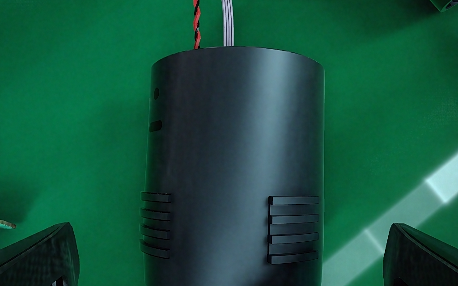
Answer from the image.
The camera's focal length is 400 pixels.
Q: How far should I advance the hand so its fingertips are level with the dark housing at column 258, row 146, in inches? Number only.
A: 0.7
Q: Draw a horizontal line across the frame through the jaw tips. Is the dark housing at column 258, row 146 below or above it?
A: Above
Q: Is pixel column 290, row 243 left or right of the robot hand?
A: right
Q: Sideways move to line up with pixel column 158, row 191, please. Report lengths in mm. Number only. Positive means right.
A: -19
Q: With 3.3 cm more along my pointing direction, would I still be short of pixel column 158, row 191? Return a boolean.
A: False
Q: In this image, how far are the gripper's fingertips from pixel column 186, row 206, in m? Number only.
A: 0.017
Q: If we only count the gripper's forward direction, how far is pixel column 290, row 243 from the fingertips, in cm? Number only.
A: 0.8
